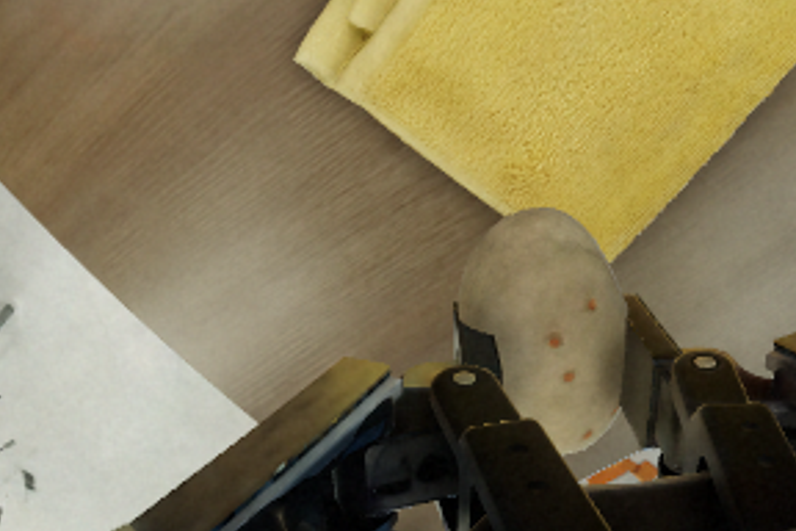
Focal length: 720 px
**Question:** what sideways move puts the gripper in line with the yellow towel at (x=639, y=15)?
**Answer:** Right 5.8 centimeters.

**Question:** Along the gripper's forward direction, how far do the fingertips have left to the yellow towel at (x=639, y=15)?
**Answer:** About 12.1 centimeters.

